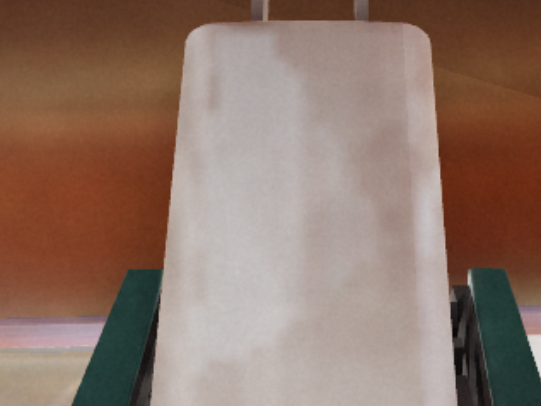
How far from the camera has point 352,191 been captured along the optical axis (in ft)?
0.279

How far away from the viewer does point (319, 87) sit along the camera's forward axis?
3.58 inches

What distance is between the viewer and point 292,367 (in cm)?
7.7

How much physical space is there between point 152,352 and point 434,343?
0.093 feet

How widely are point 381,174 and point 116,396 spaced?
33 mm

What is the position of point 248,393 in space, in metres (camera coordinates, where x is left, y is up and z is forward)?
(0.002, -0.016, 0.077)

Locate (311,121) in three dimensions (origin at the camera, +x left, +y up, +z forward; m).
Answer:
(-0.004, 0.008, 0.089)

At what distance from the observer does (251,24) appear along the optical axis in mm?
95

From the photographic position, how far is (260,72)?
9.2 centimetres

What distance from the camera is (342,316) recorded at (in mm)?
79

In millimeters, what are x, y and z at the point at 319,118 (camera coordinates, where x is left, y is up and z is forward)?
(-5, 9, 89)

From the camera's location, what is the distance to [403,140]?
88 millimetres

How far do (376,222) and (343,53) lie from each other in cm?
2.0

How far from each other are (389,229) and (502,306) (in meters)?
0.017

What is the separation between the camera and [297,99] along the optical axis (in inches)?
3.56

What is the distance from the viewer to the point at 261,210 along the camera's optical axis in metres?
0.085
